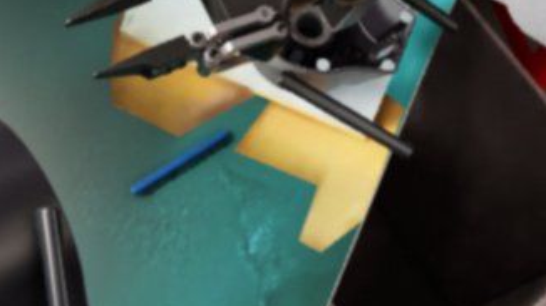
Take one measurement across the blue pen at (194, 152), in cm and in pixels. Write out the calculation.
True size ≈ 10.7 cm
Endpoints: (131, 192), (230, 130)
Size in the image = sqrt((230 - 131)^2 + (192 - 130)^2) = 117 px
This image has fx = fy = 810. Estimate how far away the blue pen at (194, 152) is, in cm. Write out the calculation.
Distance from the camera = focal length * true size / size in the image = 810 * 10.7 / 117 = 74.1 cm
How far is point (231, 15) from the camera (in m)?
0.494
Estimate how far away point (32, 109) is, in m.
0.730
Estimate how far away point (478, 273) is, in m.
1.337
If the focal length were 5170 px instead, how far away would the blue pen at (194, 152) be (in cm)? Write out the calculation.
Distance from the camera = focal length * true size / size in the image = 5170 * 10.7 / 117 = 472.8 cm
